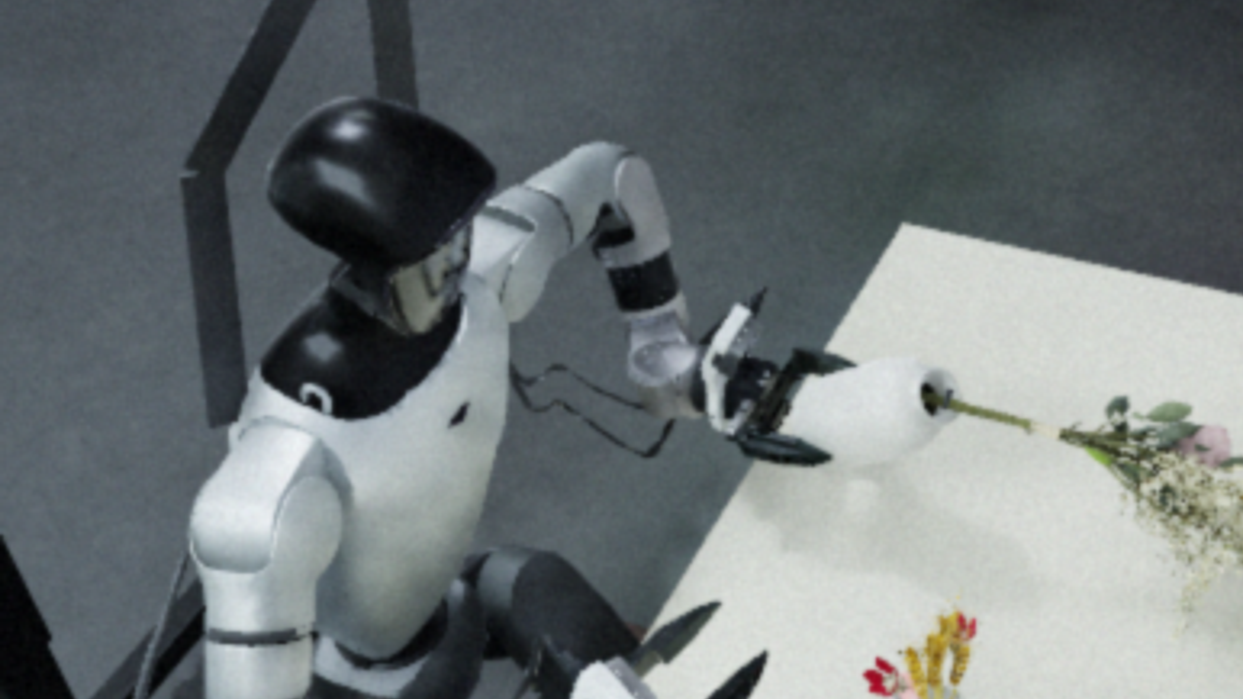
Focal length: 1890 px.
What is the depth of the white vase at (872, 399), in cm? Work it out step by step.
Actual size: about 7.8 cm
Endpoints: (864, 363), (888, 460)
Size in pixels = sqrt((888 - 864)^2 + (460 - 363)^2) = 100 px
Depth = focal length * actual size / size in pixels = 1890 * 7.8 / 100 = 147.4 cm
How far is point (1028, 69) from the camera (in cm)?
340.2
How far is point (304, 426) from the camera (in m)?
1.253
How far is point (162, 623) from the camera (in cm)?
123.8
